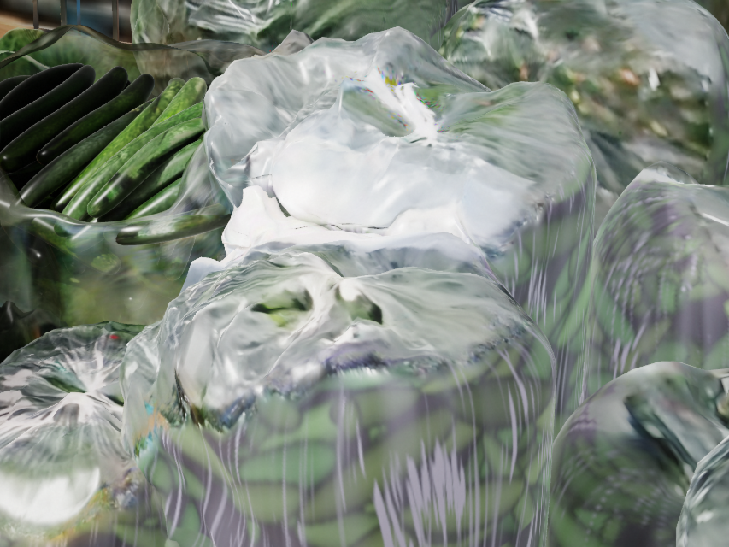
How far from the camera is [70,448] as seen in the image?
11.427ft

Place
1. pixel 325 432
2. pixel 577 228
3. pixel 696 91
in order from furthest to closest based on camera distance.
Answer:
pixel 696 91
pixel 577 228
pixel 325 432

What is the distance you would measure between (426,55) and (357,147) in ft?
0.683

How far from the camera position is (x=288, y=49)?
397.8 centimetres

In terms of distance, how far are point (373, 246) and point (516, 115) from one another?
343mm

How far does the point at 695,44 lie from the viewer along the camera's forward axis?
4213 millimetres

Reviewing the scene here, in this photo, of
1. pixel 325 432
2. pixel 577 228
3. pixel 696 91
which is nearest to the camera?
pixel 325 432

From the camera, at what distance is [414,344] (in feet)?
10.903

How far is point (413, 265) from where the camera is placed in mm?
3547

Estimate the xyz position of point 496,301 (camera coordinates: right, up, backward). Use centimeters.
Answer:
(16.1, -3.4, -342.4)

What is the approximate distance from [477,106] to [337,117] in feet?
0.641

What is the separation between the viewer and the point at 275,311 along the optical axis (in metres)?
3.399

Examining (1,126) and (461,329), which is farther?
(1,126)

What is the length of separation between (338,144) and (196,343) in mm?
500

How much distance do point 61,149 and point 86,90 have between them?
147 mm

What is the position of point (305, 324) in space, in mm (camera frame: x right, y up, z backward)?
(-72, -62, -3394)

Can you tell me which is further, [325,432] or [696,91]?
[696,91]

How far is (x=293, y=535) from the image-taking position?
331.5 cm

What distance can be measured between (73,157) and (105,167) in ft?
0.246

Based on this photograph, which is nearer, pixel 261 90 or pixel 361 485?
pixel 361 485

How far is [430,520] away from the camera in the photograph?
332.7 centimetres

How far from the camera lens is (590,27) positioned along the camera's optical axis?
424.3 centimetres

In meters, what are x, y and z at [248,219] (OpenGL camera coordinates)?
(-0.156, 0.073, -3.758)
